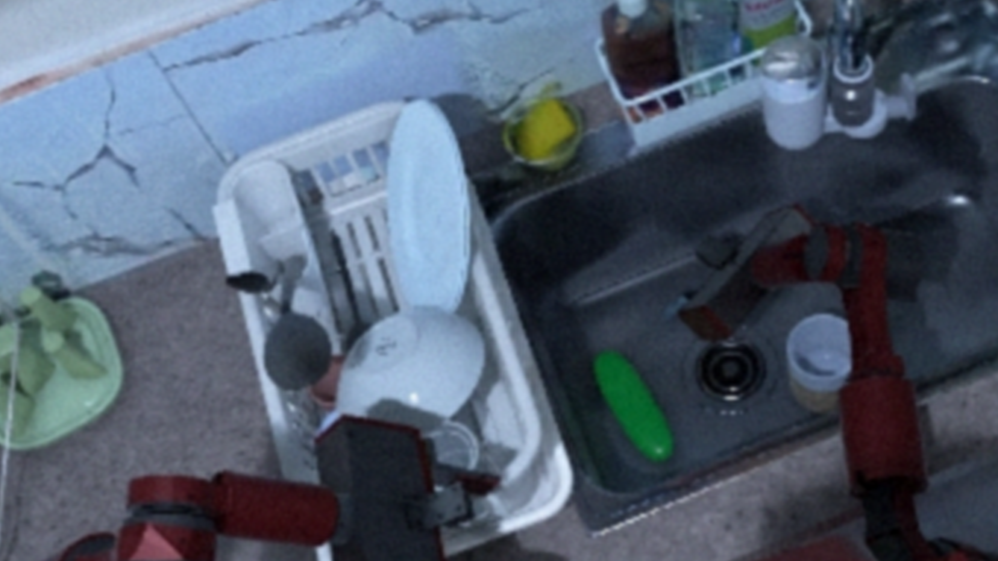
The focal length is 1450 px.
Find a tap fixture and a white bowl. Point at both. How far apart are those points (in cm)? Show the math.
Tap fixture: at (855, 113), depth ≈ 136.0 cm
White bowl: at (397, 356), depth ≈ 128.2 cm
Offset in the image plane ≈ 47.3 cm
Depth offset = 136.0 − 128.2 = 7.8 cm
Straight-line distance = √(offset in the image plane² + depth offset²) = √(47.3² + 7.8²) = 47.9 cm
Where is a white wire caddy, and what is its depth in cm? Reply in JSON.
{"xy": [714, 107], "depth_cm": 158.1}
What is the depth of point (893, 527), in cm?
125.5
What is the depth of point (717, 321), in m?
1.498
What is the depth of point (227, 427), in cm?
149.8
